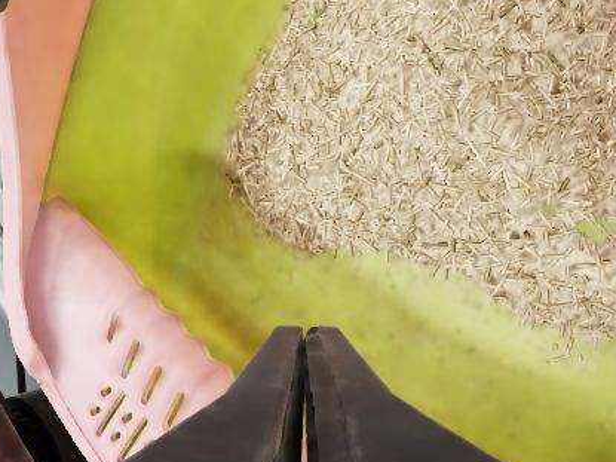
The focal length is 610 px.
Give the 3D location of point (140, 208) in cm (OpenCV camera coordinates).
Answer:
(-7.7, -0.9, 27.3)

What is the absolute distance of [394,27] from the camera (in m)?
0.222

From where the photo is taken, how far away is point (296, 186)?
255 millimetres

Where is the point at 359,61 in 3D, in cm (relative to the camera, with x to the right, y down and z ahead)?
(2.0, -6.6, 23.1)

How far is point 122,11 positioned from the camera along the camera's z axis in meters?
0.214

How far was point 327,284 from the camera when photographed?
25.5 centimetres

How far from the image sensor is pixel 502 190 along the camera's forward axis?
20.8 centimetres

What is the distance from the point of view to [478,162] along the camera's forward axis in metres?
0.212

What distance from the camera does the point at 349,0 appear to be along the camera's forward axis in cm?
23.1

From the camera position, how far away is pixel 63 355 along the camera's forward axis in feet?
0.719

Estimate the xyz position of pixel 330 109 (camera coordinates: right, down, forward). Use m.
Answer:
(0.009, -0.048, 0.238)

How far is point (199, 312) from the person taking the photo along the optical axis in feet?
0.950
